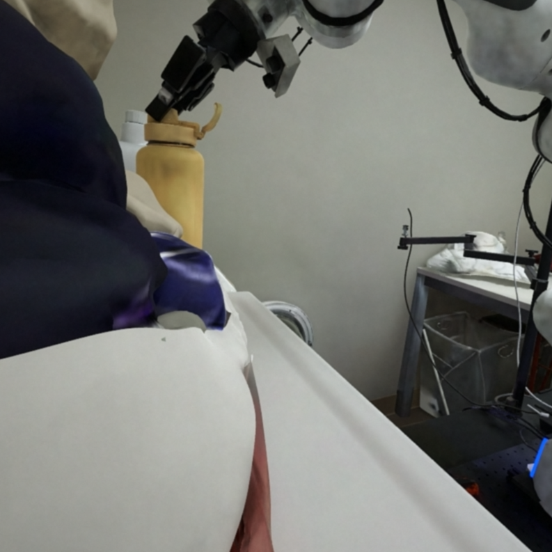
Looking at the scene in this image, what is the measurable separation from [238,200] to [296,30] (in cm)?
72.4

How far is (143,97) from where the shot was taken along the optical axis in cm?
112.7

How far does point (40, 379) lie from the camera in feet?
0.22

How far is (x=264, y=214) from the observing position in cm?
143.2

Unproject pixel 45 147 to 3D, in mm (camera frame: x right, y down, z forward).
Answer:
(-89, -50, 127)

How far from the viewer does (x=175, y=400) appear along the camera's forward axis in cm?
9.4

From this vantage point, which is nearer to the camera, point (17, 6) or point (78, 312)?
point (78, 312)

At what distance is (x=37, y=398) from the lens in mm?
67

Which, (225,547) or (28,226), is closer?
(28,226)

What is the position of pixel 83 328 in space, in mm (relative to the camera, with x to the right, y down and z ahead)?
(-43, 11, 78)

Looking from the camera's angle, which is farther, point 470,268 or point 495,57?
point 470,268

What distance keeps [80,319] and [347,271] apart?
5.498 feet

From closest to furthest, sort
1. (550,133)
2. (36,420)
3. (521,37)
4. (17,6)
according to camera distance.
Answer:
(36,420) < (17,6) < (521,37) < (550,133)

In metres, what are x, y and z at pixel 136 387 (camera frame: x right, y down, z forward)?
(-0.033, 0.026, 0.083)

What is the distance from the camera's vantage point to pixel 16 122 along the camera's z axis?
0.392 feet

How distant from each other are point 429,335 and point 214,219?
141.1 cm

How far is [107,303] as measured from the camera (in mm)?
83

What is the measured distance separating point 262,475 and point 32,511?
0.09m

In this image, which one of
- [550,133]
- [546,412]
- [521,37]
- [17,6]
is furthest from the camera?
[546,412]

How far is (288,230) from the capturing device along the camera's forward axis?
1502 mm

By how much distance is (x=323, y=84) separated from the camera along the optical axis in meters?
1.37

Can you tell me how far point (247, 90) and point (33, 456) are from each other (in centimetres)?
142.0

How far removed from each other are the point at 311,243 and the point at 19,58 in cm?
147.8
